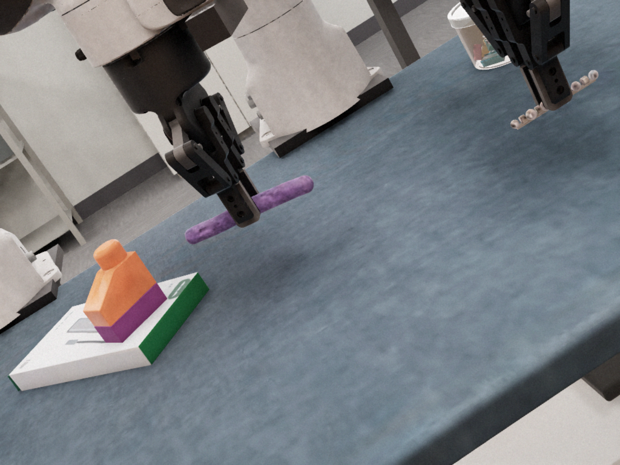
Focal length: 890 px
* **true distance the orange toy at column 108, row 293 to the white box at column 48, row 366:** 11.5 cm
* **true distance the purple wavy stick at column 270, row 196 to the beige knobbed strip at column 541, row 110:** 23.1 cm
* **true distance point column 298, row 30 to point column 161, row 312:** 43.6 cm
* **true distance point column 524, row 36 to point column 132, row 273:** 40.7 cm
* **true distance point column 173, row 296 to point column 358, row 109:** 40.5 cm
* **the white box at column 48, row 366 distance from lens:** 85.7 cm
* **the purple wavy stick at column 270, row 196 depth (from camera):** 75.2 cm
